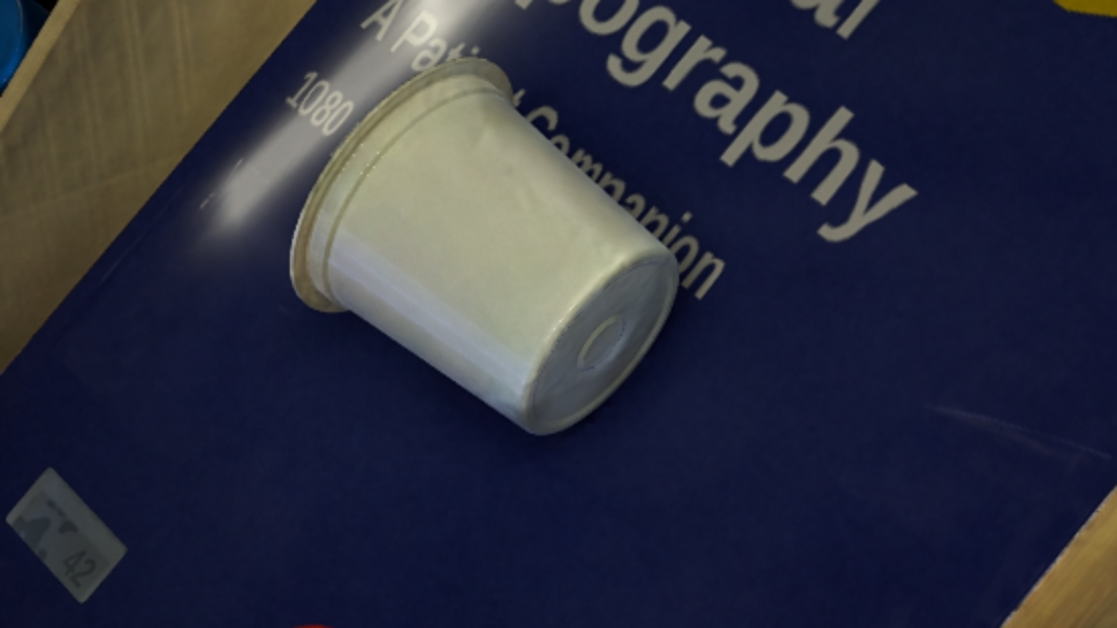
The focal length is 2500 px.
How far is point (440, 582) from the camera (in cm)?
41.3
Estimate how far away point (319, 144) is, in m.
0.454
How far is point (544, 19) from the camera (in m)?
0.444
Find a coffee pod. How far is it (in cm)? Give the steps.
Position in the image: (426, 248)
Edge pixels: (350, 133), (612, 394)
Size in the image = sqrt((612 - 350)^2 + (394 - 133)^2) = 370 px
Real size: about 6.1 cm
Depth = focal length * real size / size in the image = 2500 * 6.1 / 370 = 41.2 cm
